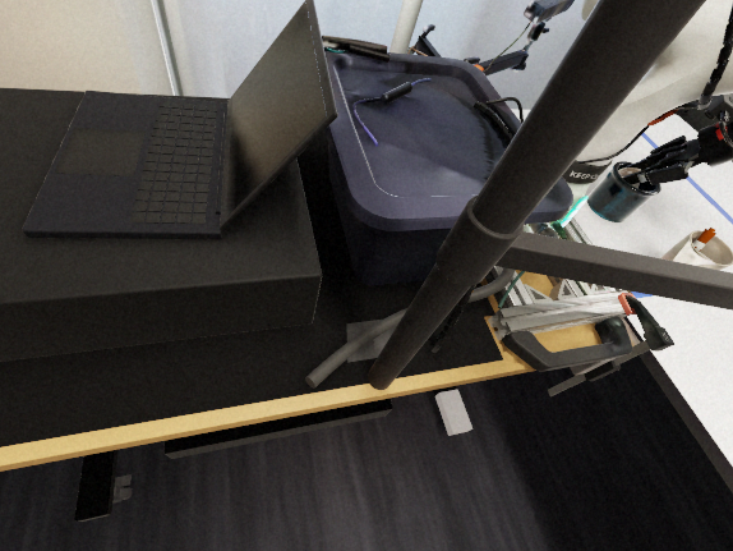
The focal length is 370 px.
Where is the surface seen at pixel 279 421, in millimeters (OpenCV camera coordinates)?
(-234, 387, 959)

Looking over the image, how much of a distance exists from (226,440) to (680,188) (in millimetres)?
1345

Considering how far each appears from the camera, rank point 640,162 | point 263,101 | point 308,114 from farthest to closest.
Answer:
point 640,162 → point 263,101 → point 308,114

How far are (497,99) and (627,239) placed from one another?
0.469 meters

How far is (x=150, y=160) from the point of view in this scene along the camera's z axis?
1.525 feet

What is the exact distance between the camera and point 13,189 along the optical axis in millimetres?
414

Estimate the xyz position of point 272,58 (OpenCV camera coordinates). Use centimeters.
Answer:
(-12.6, -29.0, 48.7)

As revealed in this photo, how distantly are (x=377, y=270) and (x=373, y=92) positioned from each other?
0.276 meters

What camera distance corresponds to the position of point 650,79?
0.509 m

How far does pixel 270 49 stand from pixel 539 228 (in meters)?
0.501

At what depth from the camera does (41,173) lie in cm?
43.5

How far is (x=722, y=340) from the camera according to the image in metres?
0.711

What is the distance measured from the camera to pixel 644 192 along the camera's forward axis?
2.555 ft

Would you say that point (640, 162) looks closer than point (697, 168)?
Yes

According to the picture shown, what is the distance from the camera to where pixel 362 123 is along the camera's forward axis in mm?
508

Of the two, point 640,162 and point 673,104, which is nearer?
point 673,104

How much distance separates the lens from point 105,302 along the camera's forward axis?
0.378 metres
